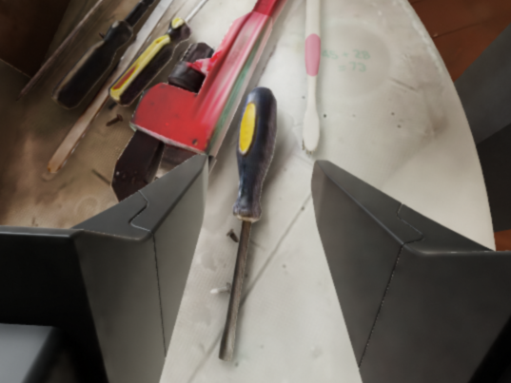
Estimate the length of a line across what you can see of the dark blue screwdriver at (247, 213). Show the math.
Actual span ≈ 17.3 cm
Opposite edges: (232, 352), (262, 86)
Span in the image = √((262 - 232)² + (352 - 86)²) = 268 px
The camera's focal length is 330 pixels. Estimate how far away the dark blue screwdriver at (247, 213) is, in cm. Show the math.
Distance = focal length · actual span / span in the image = 330 · 17.3 / 268 = 21.3 cm
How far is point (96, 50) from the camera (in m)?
0.27
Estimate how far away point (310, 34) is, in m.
0.26
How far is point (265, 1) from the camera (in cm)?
26.9
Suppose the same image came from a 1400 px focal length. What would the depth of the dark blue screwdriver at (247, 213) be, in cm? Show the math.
Distance = focal length · actual span / span in the image = 1400 · 17.3 / 268 = 90.4 cm
